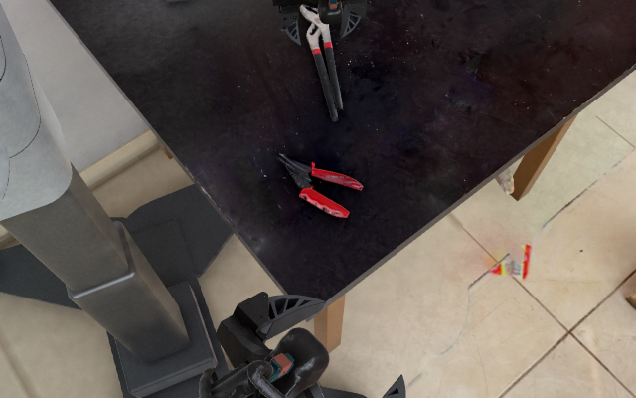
| distance camera to the red handled wire stripper near 324,204 | 0.898 m |
| the water pump pliers near 320,65 observed depth | 1.016 m |
| camera distance point 130,390 minus point 43,241 | 0.578 m |
| distance point 43,241 to the red handled wire stripper near 324,204 | 0.400 m |
| viewer distance to point 150,392 | 1.500 m |
| point 87,224 camera range | 0.882 m |
